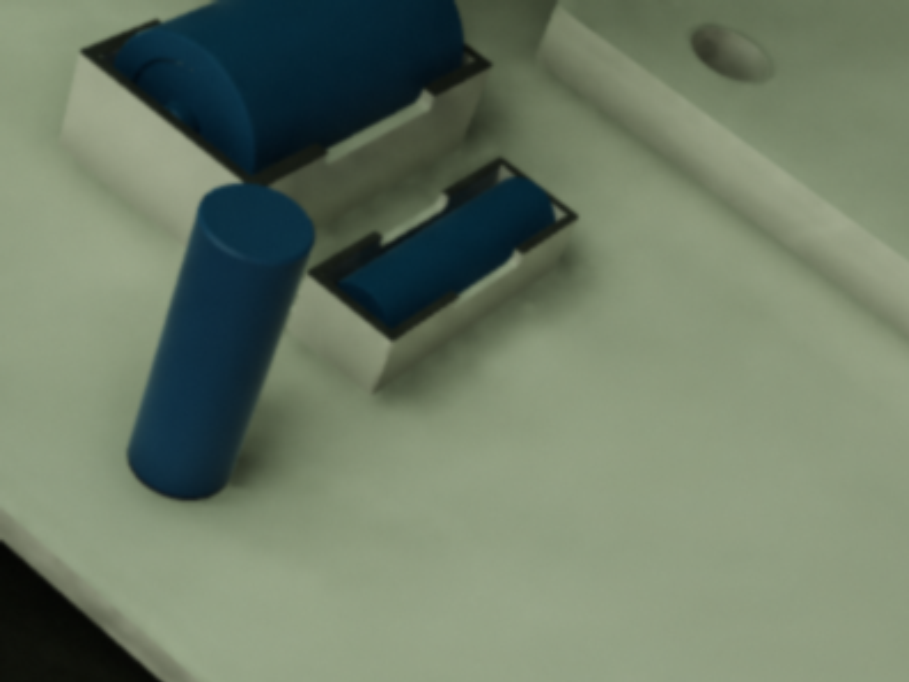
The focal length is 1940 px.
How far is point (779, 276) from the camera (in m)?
0.38
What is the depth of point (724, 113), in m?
0.39
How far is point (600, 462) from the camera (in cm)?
32.3
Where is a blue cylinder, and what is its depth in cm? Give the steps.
Location: (214, 368)
Opposite edges: (163, 324), (272, 360)
Size in pixels = sqrt((272 - 163)**2 + (360 - 324)**2) = 115 px
Physical size ~ 1.6 cm
Distance = focal length * physical size / size in pixels = 1940 * 1.6 / 115 = 27.0 cm
